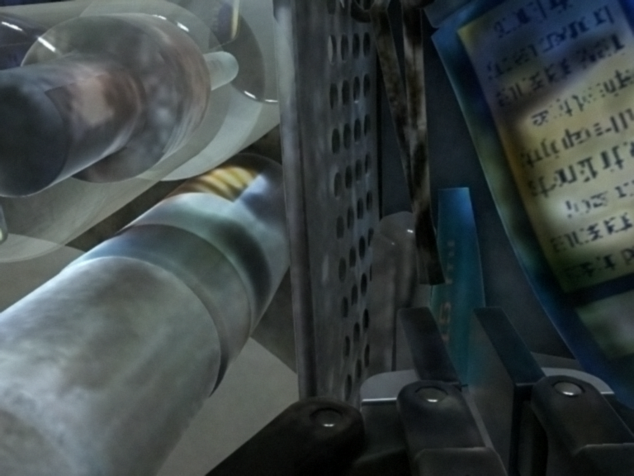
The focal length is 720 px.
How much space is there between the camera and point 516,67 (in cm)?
15.2

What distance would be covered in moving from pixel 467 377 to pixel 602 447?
0.07 metres

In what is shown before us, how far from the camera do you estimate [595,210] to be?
0.487 feet

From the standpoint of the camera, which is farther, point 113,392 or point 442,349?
point 442,349

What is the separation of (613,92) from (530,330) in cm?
7.6

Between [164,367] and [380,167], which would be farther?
[380,167]

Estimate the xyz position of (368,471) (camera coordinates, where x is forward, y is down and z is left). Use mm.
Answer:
(118, 38, -8)

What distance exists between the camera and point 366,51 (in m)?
0.18

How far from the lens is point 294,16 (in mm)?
124

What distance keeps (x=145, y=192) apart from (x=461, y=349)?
0.10m

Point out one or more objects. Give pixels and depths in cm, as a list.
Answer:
- nail scissors [414,143]: 15.4 cm

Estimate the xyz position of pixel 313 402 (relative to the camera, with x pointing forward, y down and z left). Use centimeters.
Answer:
(12.4, 2.8, 0.1)

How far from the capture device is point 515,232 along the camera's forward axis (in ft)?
0.52

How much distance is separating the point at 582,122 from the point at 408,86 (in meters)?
0.04

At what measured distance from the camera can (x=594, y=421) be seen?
117mm

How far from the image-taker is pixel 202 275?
0.414 ft

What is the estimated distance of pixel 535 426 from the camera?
0.418 feet

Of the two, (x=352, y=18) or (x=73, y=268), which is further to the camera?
(x=352, y=18)
